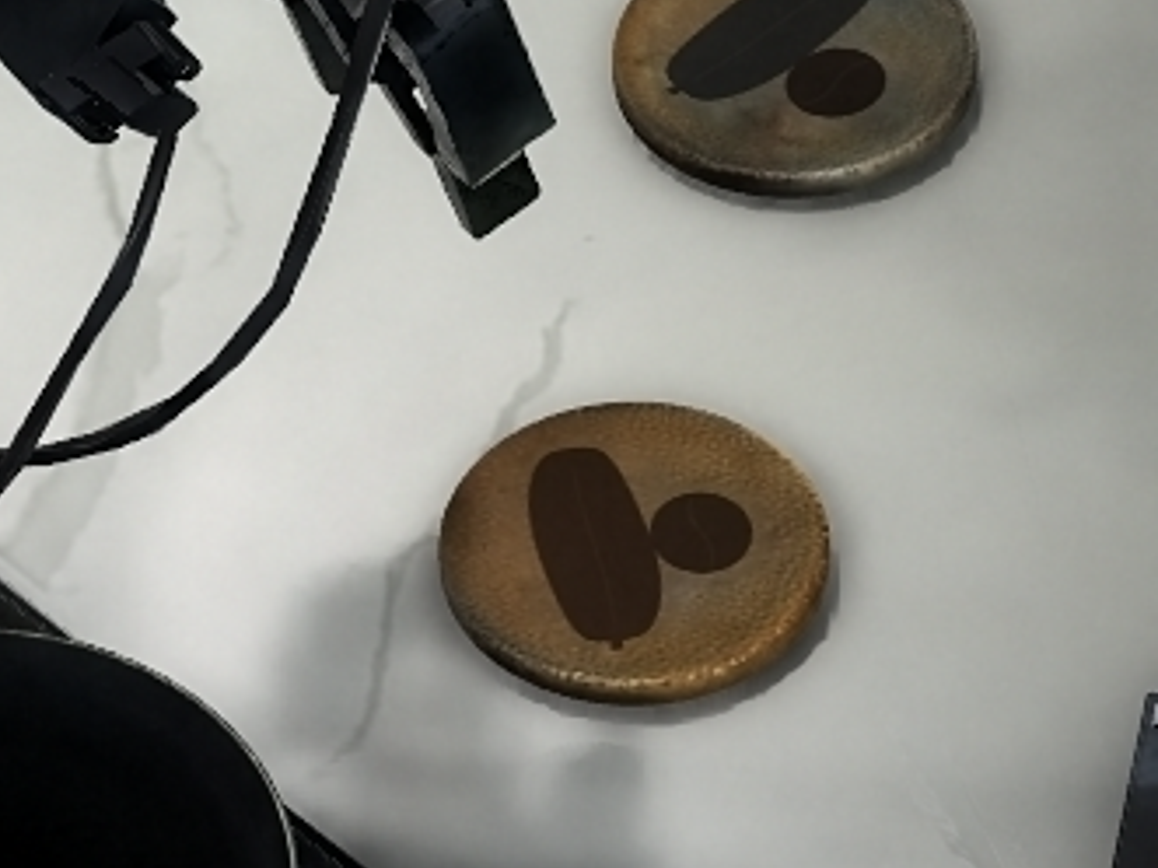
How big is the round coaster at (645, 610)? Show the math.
Real size ≈ 10.2 cm
Edge pixels: (437, 554), (828, 554)
Apparent size = 828 - 437 = 391 px
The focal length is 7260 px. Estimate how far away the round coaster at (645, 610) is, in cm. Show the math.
Depth = focal length · real size / apparent size = 7260 · 10.2 / 391 = 189.4 cm
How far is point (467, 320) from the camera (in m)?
1.979
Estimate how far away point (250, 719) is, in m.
1.888
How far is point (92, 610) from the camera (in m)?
1.917
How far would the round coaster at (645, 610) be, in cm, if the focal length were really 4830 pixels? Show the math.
Depth = focal length · real size / apparent size = 4830 · 10.2 / 391 = 126.0 cm
